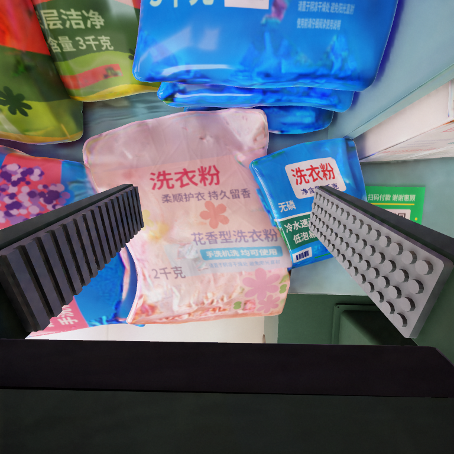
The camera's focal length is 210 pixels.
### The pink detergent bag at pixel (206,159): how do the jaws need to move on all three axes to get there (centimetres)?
3.2 to the left; 0.5 up; 20.0 forward

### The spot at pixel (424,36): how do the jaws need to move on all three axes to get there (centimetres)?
17.8 to the right; 11.7 up; 12.6 forward

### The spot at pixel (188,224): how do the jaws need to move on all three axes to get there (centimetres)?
5.6 to the left; 7.9 down; 15.2 forward

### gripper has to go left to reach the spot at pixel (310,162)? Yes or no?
no

